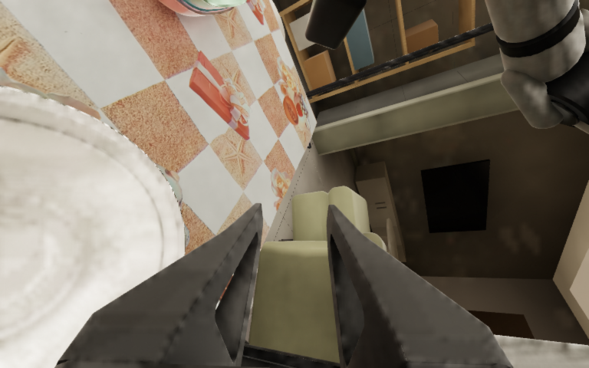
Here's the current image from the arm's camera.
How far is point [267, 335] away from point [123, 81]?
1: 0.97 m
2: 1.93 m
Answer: 1
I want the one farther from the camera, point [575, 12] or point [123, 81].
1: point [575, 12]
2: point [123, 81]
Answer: 1
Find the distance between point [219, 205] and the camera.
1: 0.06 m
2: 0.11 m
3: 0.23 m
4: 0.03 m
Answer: 3
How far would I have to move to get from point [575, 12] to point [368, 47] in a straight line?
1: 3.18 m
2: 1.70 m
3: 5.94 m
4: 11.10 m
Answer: 2
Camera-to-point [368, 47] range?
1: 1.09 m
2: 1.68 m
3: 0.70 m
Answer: 2
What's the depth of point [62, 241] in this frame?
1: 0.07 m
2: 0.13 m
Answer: 2
